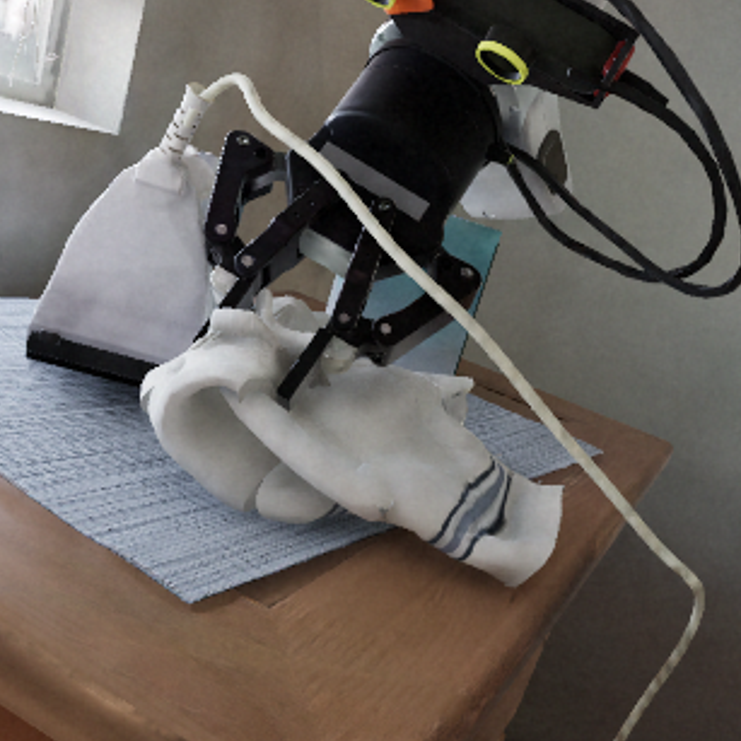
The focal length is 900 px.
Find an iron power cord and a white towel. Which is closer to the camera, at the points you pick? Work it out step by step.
Iron power cord: at (638, 708), depth ≈ 50.8 cm
White towel: at (360, 442), depth ≈ 40.0 cm
Compare the depths: 40.0 < 50.8
Answer: white towel
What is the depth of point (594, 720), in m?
1.181
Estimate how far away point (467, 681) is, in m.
0.330
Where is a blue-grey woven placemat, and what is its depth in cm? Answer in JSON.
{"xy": [54, 433], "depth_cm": 42.6}
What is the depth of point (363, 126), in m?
0.408
